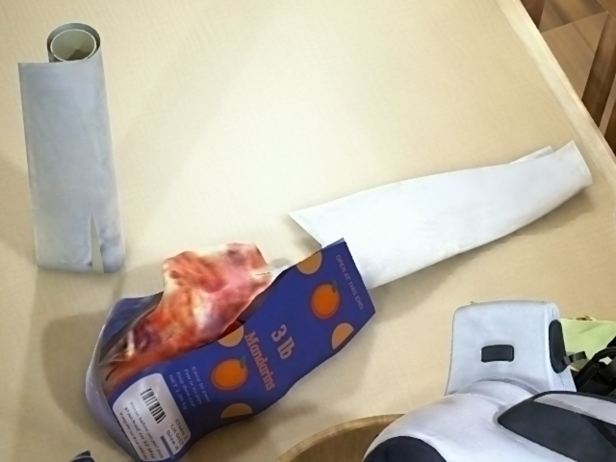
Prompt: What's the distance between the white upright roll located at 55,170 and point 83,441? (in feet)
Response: 0.8 ft.

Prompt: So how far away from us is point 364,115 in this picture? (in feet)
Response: 8.1 ft.

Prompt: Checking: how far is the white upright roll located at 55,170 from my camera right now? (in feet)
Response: 7.4 ft.

